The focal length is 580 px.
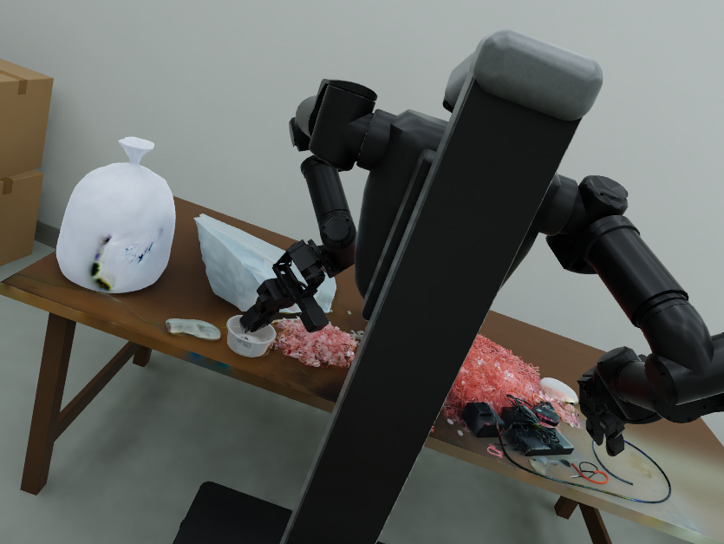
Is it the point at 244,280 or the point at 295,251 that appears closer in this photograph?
the point at 295,251

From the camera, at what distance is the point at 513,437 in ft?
4.686

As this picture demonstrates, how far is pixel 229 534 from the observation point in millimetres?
1393

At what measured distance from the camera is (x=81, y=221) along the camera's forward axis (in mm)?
1311

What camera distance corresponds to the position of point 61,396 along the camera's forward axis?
1.547 metres

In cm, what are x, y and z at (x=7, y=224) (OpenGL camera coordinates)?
(-156.1, 21.0, -249.2)

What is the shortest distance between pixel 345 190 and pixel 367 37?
0.622 meters

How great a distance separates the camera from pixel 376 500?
974mm

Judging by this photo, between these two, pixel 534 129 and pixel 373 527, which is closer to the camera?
pixel 534 129

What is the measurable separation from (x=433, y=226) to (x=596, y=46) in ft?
5.703

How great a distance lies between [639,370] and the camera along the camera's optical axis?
3.206 feet

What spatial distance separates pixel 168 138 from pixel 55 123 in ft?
1.883

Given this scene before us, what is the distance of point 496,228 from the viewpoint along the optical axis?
792mm

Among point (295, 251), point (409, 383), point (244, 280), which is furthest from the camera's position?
point (244, 280)

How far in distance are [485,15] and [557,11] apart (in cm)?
25.6

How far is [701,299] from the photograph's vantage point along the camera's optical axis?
93.86 inches

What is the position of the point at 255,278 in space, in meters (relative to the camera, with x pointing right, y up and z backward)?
(-0.250, -0.014, -1.352)
